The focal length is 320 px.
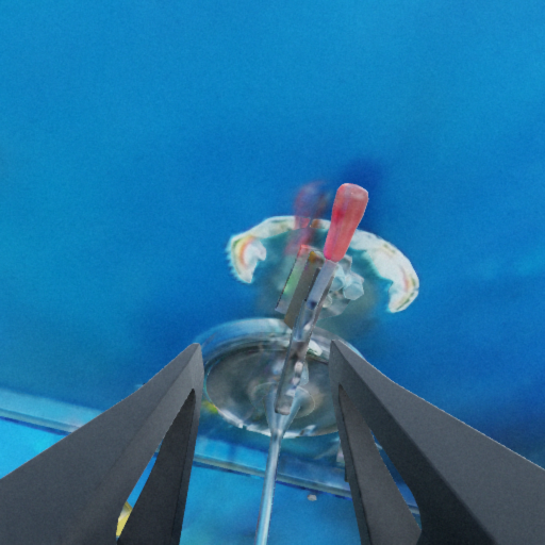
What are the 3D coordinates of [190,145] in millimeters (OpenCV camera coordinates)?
(-40, -62, 157)

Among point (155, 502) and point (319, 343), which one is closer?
point (155, 502)

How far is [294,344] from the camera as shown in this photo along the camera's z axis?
18.2 cm

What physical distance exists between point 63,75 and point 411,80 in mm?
151

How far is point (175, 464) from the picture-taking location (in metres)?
0.088

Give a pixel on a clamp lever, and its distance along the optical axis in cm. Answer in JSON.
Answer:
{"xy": [334, 252], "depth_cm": 15.0}

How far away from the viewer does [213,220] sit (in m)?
0.182

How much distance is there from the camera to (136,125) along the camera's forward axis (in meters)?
0.155

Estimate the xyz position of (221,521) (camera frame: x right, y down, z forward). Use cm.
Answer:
(-7.3, 36.0, 46.6)

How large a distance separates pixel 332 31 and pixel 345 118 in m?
0.032

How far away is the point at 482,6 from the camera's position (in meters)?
0.113

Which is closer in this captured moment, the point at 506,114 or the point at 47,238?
the point at 506,114

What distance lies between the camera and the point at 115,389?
12.47 inches

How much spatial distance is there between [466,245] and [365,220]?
5.6cm

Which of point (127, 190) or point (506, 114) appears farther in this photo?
point (127, 190)

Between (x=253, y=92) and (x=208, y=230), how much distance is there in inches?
3.05

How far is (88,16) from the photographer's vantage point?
130 millimetres

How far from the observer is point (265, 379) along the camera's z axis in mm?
240
